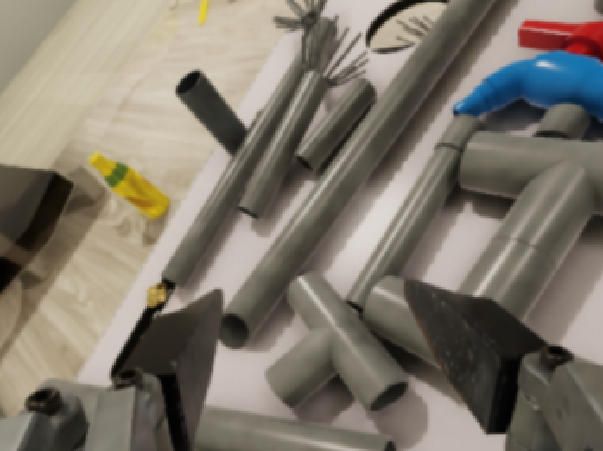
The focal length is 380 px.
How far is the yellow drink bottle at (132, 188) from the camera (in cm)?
72.1
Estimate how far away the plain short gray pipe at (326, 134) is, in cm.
28.4
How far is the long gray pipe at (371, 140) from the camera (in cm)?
26.7
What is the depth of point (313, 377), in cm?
20.3
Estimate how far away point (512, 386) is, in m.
0.078
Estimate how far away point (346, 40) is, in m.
0.357
